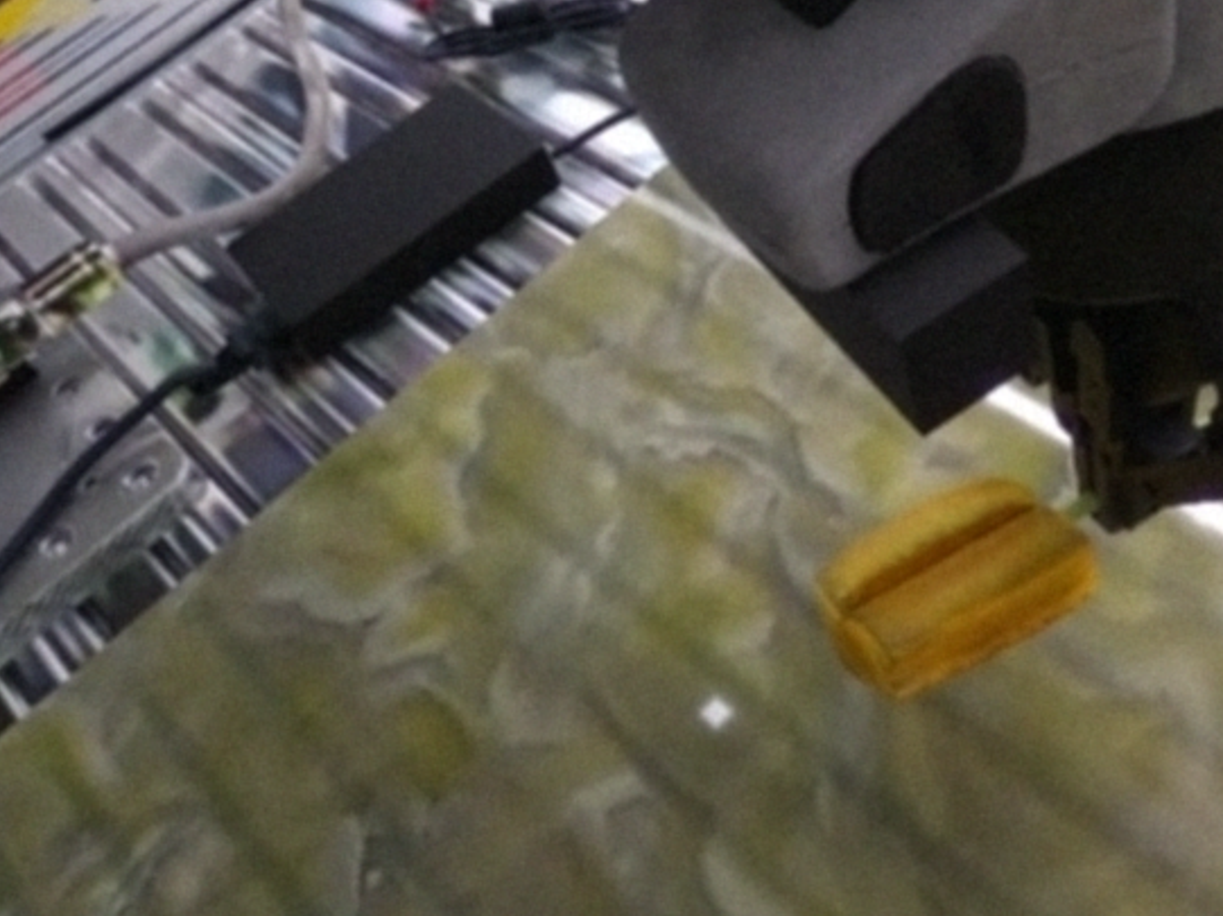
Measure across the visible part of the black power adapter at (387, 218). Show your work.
Physical size ~ 17.6 cm
Endpoints: (224, 338), (518, 124)
Apparent size = sqrt((518 - 224)**2 + (338 - 124)**2) = 364 px
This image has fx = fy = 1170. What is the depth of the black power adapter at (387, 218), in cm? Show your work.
Distance = focal length * physical size / apparent size = 1170 * 17.6 / 364 = 56.6 cm
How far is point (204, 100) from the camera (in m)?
0.711
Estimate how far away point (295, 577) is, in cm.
48.9
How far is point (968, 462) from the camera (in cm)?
43.9
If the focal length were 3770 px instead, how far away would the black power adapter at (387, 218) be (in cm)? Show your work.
Distance = focal length * physical size / apparent size = 3770 * 17.6 / 364 = 182.3 cm
